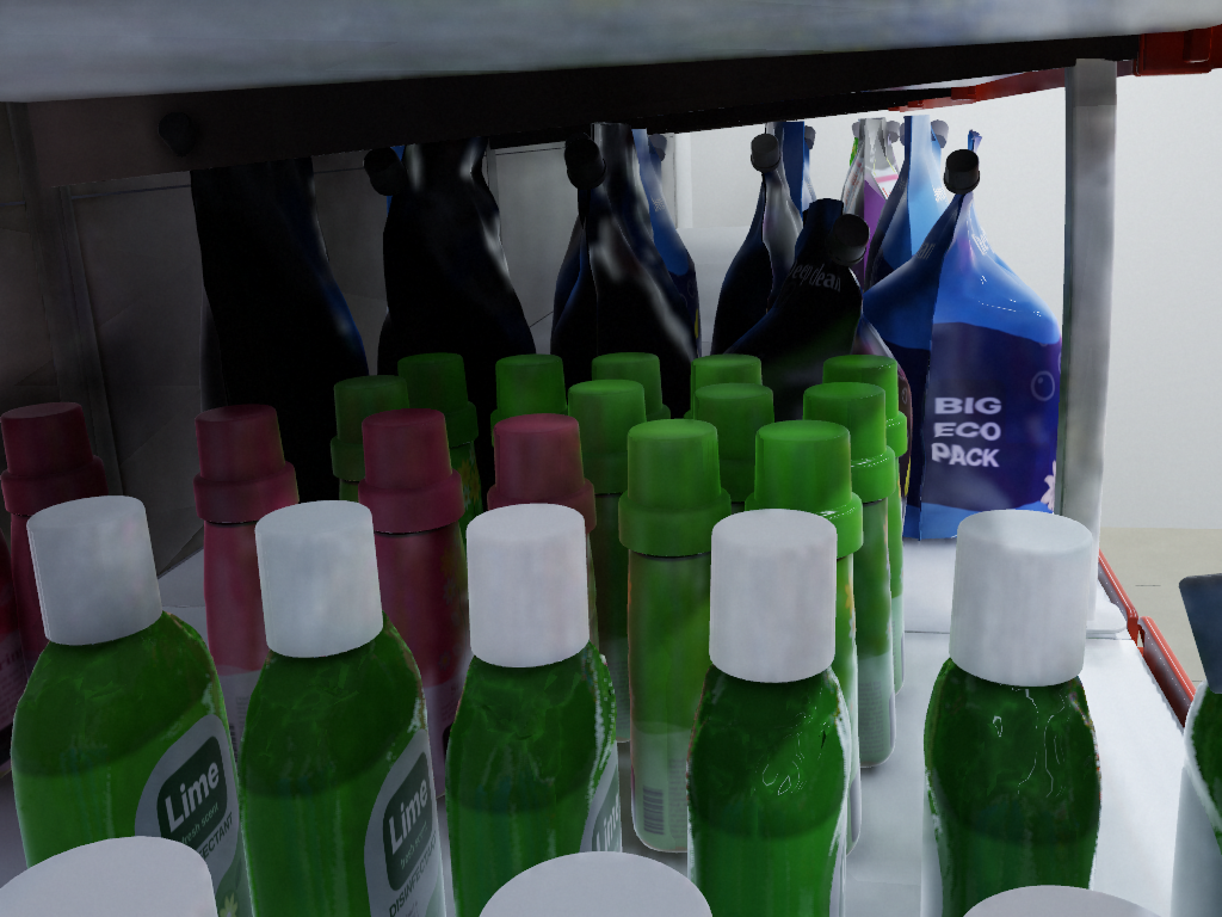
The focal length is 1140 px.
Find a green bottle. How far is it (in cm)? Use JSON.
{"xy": [787, 779], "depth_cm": 25.9}
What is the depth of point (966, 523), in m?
0.27
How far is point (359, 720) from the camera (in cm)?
29.3
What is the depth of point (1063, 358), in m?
0.57
